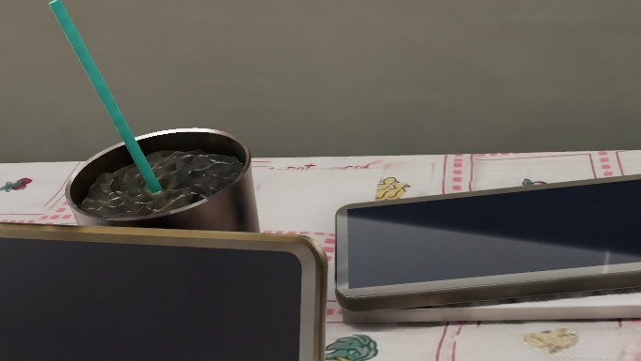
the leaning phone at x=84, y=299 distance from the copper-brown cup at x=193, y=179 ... 7.4cm.
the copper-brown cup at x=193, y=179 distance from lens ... 37.1cm.
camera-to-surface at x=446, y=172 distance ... 47.1cm.
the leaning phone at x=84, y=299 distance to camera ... 32.3cm.
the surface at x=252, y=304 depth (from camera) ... 30.3cm.
